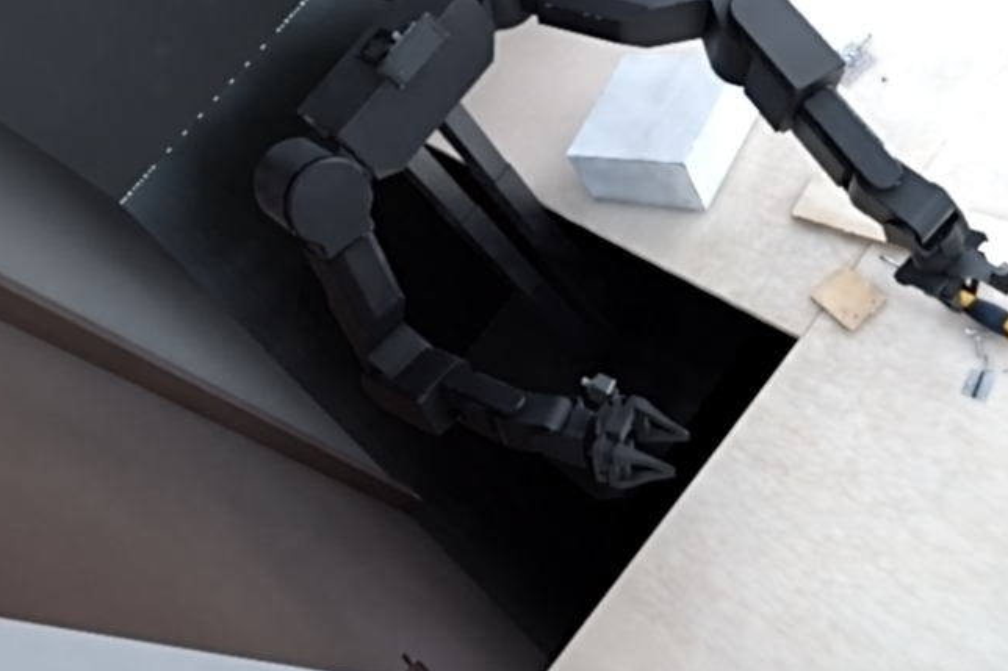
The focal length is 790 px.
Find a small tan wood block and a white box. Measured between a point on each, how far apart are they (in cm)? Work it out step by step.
Small tan wood block: pixel (844, 285), depth ~ 113.7 cm
White box: pixel (694, 125), depth ~ 125.0 cm
Difference in the image plane ~ 31.6 cm
Depth difference = 125.0 - 113.7 = 11.3 cm
Distance = sqrt(difference in the image plane**2 + depth difference**2) = sqrt(31.6**2 + 11.3**2) = 33.6 cm
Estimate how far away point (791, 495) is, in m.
1.03
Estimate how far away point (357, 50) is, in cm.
107.0
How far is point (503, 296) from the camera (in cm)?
240.6
